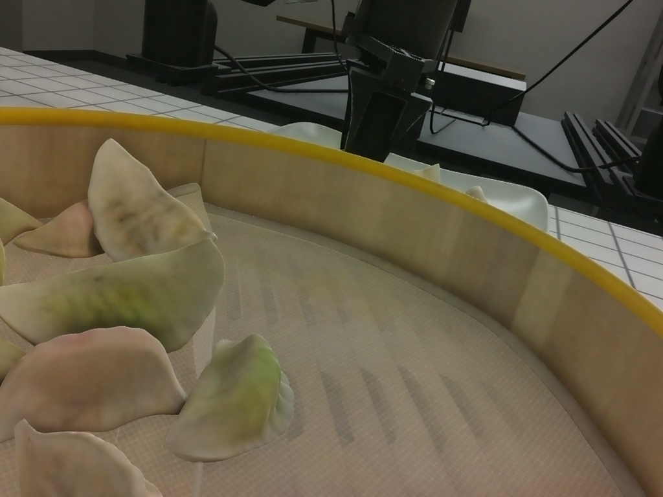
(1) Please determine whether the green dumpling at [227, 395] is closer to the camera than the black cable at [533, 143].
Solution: Yes.
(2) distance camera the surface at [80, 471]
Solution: 3.9 inches.
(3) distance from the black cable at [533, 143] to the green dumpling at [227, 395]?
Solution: 34.1 inches.
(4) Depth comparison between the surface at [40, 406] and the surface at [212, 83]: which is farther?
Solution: The surface at [212, 83].
